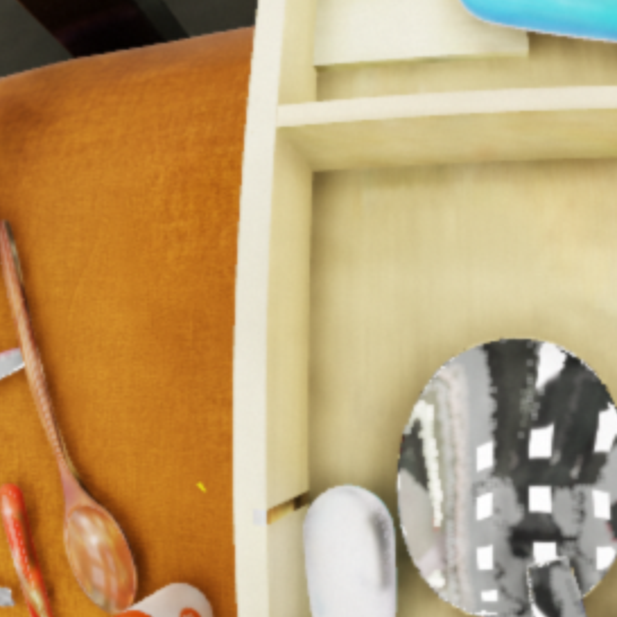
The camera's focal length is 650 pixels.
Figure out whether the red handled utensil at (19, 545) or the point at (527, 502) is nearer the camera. The point at (527, 502).
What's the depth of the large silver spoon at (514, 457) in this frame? 161 mm.
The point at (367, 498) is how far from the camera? 164 mm.
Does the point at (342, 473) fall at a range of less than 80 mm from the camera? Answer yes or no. No.
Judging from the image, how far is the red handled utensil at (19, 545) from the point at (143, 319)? 151 mm.
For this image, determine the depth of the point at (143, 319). 336 mm.
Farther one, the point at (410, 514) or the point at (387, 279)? The point at (387, 279).
